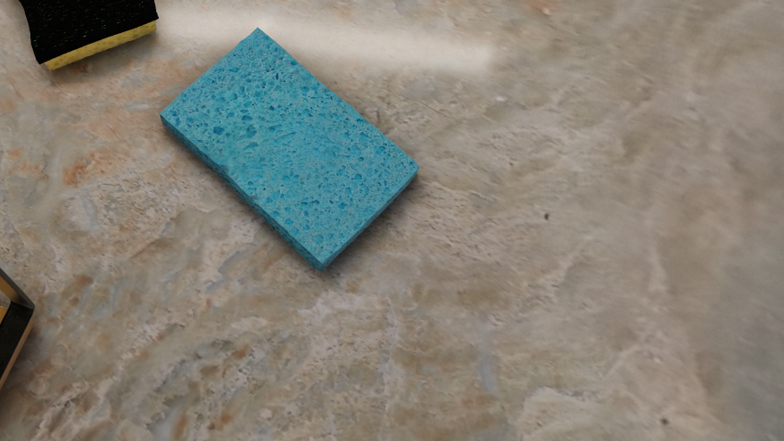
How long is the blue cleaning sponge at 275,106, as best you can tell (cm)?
About 12.1 cm
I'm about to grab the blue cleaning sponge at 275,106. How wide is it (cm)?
About 7.6 cm
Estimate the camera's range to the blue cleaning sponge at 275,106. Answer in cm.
About 54.5 cm
